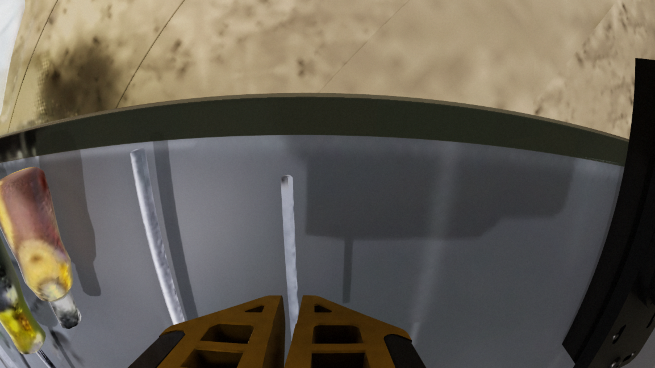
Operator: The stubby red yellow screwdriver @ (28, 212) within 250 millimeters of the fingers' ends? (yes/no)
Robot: Yes.
